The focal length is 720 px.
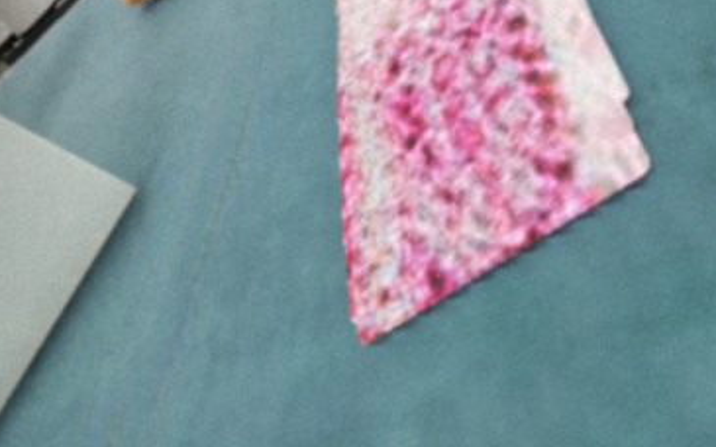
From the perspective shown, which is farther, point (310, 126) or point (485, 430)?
point (310, 126)

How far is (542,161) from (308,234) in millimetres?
86

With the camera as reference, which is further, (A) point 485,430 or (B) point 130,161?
(B) point 130,161

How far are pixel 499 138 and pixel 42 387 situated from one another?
0.226 metres

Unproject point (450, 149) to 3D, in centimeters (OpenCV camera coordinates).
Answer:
(2.6, -2.1, 19.8)

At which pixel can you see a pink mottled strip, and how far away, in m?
[450, 202], 0.188 m

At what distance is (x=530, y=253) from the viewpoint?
0.537ft

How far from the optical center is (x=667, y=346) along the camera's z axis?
0.130 meters

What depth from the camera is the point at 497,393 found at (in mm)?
153

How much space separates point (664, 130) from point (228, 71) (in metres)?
0.233

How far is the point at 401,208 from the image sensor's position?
0.201 m

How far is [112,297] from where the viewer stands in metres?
0.310

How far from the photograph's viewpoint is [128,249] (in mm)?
321

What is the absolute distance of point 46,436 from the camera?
0.955 feet

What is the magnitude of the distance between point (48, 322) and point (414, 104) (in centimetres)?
20.5

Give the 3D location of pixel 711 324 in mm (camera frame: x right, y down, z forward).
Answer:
(64, 18, 126)

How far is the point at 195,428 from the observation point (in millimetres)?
225
